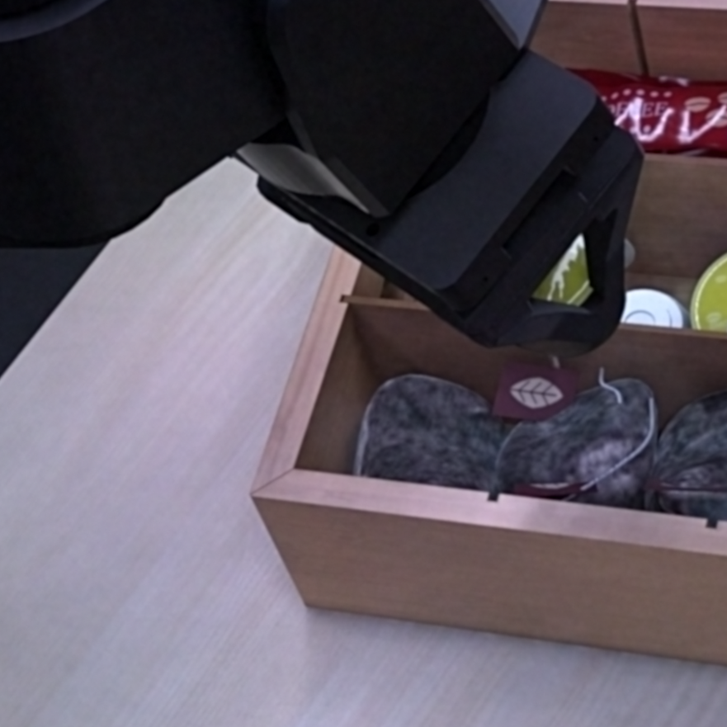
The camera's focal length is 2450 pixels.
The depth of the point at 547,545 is 0.764 m.
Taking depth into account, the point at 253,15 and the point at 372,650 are 0.338 m apart.
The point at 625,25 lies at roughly 0.884 m from the camera.
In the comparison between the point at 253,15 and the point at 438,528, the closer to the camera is the point at 253,15.
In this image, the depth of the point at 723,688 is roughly 0.797 m.
